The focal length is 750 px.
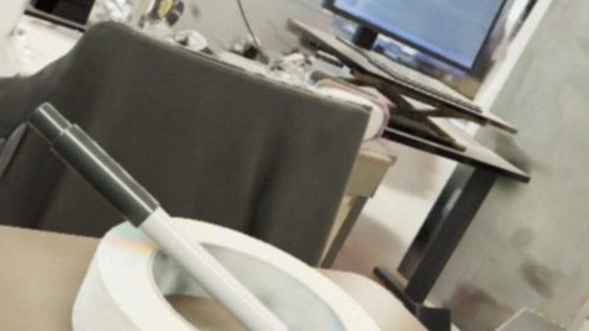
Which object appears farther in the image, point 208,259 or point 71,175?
point 71,175

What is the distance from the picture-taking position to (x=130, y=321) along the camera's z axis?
0.22 m

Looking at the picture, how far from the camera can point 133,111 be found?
93.3cm

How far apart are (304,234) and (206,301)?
851 mm

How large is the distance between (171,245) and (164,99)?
69.5 centimetres

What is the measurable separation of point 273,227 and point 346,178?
0.479 ft

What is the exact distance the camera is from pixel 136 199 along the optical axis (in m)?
0.26

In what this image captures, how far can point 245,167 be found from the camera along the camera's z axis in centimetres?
103.4

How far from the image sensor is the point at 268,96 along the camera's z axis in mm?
995

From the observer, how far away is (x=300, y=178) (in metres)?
1.09

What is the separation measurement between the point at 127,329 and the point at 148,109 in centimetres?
74.0

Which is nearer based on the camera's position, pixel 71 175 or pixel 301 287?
pixel 301 287

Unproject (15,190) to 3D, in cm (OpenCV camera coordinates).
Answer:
(-34.8, 3.2, 93.9)

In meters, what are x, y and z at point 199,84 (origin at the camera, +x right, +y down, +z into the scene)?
(-0.119, -0.102, 0.945)

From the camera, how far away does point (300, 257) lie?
1169 mm

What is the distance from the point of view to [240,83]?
0.97 meters

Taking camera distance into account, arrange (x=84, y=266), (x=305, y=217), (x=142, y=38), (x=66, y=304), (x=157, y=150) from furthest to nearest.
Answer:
(x=305, y=217)
(x=157, y=150)
(x=142, y=38)
(x=84, y=266)
(x=66, y=304)
